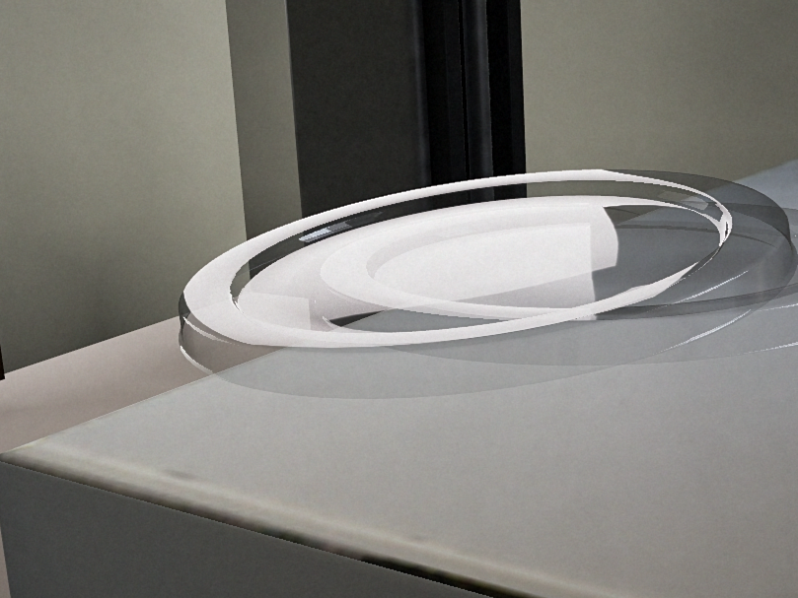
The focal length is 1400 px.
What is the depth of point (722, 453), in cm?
20.5
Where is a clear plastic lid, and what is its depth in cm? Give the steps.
Position in the image: (428, 276)
Endpoints: (180, 328), (790, 241)
Size in pixels = sqrt((790 - 180)^2 + (328 - 241)^2) = 616 px
True size ≈ 11.4 cm
Distance = focal length * true size / size in pixels = 1400 * 11.4 / 616 = 25.9 cm
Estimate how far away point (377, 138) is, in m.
0.840
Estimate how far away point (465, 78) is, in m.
0.848
